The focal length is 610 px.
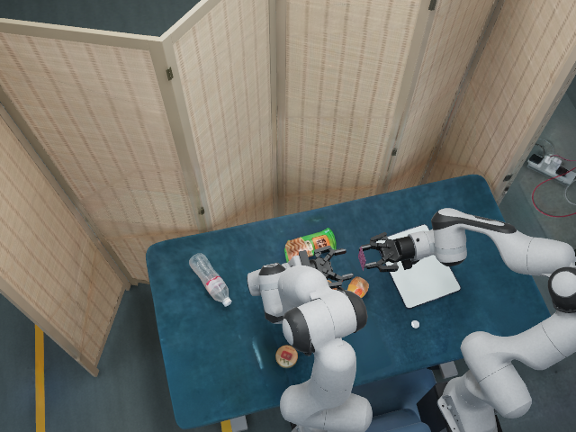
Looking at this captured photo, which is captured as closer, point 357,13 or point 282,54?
point 357,13

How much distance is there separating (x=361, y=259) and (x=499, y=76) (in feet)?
2.958

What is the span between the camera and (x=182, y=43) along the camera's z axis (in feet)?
5.309

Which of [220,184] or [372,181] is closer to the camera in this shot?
[220,184]

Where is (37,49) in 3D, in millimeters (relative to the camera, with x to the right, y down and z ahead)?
(-674, -449, 1634)

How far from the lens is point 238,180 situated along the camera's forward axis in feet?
7.865

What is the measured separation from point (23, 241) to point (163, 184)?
1.619ft

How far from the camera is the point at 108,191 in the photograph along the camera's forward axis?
88.47 inches

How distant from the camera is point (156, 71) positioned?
1.636m

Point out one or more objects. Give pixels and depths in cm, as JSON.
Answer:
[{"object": "clear water bottle", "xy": [211, 274], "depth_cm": 218.9}, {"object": "power strip", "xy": [549, 167], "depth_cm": 336.6}]

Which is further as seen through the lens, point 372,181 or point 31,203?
point 372,181

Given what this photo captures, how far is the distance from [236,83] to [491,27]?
102.2cm

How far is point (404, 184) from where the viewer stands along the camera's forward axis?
292.7 cm

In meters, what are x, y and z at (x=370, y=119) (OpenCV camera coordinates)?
(0.308, -0.362, 2.272)

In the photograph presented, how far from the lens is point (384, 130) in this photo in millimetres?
2307

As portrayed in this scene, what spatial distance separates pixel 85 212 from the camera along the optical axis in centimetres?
242.6

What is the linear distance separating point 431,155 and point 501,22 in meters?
0.912

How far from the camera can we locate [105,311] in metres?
2.795
